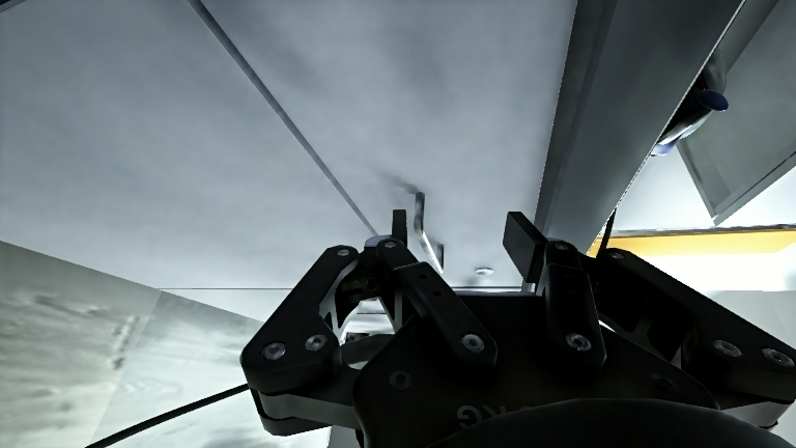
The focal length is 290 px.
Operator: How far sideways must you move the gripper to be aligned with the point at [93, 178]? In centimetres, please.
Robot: left: 29.5
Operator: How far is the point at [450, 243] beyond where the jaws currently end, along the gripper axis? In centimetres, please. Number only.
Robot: 11.6
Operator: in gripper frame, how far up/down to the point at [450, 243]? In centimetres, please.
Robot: down: 8.0
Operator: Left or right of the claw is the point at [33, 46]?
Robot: left
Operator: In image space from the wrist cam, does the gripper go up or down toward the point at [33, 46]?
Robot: up
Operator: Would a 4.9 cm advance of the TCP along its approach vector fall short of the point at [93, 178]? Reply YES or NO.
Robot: YES
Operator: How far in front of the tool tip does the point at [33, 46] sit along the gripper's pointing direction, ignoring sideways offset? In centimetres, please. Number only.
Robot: 1.5
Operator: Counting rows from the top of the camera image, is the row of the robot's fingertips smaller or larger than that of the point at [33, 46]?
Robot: larger
